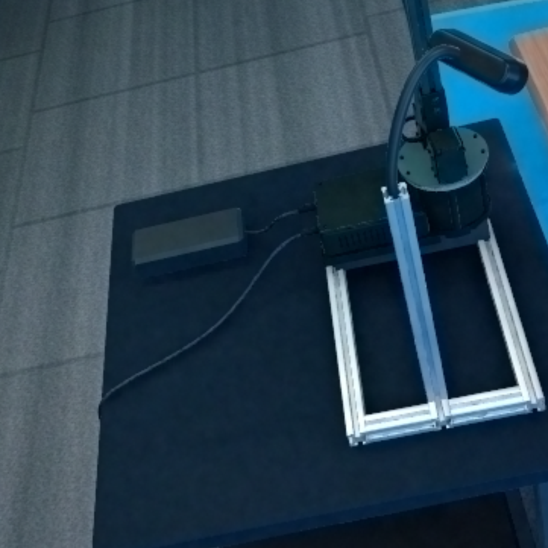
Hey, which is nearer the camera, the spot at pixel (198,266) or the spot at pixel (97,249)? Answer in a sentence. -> Checking the spot at pixel (198,266) against the spot at pixel (97,249), the one with less depth is the spot at pixel (198,266).
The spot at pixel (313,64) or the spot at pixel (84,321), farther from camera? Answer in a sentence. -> Given the spot at pixel (313,64) and the spot at pixel (84,321), the farther one from the lens is the spot at pixel (313,64).
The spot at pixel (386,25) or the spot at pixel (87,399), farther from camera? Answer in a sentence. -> Out of the spot at pixel (386,25) and the spot at pixel (87,399), the one further from the camera is the spot at pixel (386,25).
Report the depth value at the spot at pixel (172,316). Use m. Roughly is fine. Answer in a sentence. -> The spot at pixel (172,316) lies at roughly 1.2 m from the camera.
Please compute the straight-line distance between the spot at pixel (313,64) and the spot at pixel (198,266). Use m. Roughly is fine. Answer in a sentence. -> A straight line from the spot at pixel (313,64) to the spot at pixel (198,266) would be 1.7 m long.
